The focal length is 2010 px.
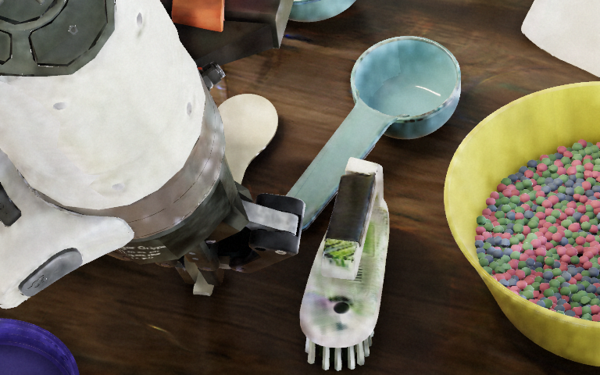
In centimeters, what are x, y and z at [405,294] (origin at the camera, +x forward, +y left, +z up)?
(105.1, -5.5, -5.6)

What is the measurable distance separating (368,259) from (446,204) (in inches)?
2.14

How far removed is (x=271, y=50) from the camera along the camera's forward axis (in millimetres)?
1194

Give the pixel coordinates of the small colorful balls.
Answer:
(576, 184)

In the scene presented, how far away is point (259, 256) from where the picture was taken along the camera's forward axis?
98.0cm

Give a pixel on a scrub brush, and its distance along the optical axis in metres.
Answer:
(339, 325), 0.998 metres

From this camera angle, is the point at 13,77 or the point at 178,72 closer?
the point at 13,77

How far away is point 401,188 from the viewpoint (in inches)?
43.58

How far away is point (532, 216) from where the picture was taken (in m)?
1.042

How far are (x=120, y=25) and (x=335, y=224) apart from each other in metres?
0.288

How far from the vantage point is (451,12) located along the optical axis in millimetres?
1215

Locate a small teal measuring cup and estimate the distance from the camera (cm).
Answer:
[422, 87], 115.4 cm

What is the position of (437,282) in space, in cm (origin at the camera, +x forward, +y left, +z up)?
(105.6, -7.2, -5.0)

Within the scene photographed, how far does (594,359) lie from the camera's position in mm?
993

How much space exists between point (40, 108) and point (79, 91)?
0.016m

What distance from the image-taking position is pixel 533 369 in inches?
39.80

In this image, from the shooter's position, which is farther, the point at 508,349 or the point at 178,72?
the point at 508,349

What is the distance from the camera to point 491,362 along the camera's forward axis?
3.330ft

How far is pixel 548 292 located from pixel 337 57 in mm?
249

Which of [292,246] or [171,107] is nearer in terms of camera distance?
[171,107]

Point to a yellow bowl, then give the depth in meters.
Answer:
(566,110), 1.068 meters
